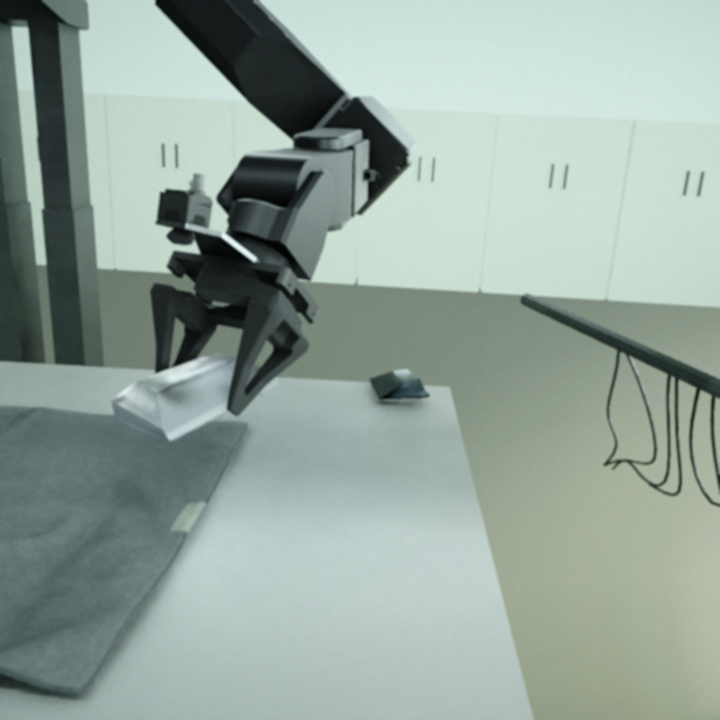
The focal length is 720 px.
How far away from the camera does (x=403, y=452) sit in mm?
626

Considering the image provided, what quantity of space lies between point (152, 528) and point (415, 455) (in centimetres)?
23.7

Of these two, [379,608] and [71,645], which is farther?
[379,608]

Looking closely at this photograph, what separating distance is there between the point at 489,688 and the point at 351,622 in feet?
0.28

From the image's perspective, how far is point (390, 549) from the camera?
18.91 inches

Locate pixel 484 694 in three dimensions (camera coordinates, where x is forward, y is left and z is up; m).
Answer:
(0.361, -0.062, -0.168)

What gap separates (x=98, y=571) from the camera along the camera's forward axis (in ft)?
1.41

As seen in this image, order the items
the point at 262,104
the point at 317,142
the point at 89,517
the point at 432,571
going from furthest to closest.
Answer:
the point at 262,104 > the point at 317,142 > the point at 89,517 > the point at 432,571

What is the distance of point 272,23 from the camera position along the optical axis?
80.6cm

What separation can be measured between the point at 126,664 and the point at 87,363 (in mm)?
790

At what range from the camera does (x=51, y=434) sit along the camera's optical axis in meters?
0.61

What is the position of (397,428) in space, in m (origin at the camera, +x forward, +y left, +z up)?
(0.673, -0.035, -0.065)

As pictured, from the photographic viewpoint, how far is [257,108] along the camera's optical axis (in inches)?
33.21

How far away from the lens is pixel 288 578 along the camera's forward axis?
17.50 inches

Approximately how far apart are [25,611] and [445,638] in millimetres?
232

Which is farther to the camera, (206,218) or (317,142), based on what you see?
(317,142)

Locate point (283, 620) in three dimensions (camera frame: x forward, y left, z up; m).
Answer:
(0.408, 0.043, -0.147)

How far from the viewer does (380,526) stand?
1.666ft

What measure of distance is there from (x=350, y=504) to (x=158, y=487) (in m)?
0.14

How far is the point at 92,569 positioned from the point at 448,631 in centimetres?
21.3

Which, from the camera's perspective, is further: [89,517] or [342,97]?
[342,97]

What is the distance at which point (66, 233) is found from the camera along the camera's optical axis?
1.02 meters

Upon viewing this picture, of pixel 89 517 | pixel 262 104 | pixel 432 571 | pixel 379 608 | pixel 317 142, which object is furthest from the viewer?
pixel 262 104
